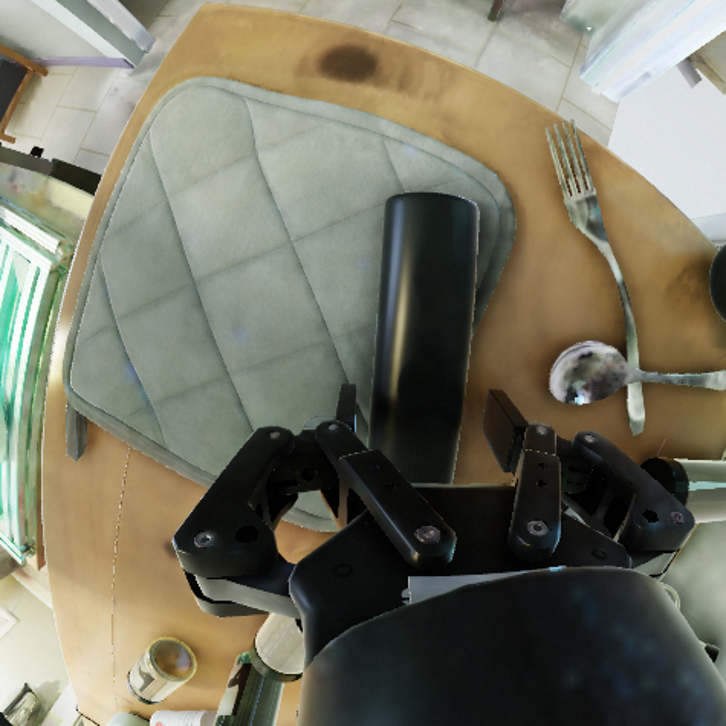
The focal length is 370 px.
**Question:** Please report the distance between the lens and the white printed container at column 193, row 725.
A: 0.136 metres B: 0.362 metres C: 0.222 metres D: 0.083 metres
**Answer:** C

**Question:** What's the z-distance of the spoon at column 578, row 369 from the camera?
A: 0.179 metres B: 0.380 metres
**Answer:** A

**Question:** From the camera, how far is the spot at column 495, row 194?
A: 0.320 metres B: 0.161 metres C: 0.041 metres D: 0.081 metres
**Answer:** B

**Question:** What's the distance between the spoon at column 578, row 369 and the remote control at column 414, row 419?
A: 0.022 metres B: 0.099 metres C: 0.047 metres D: 0.209 metres
**Answer:** B

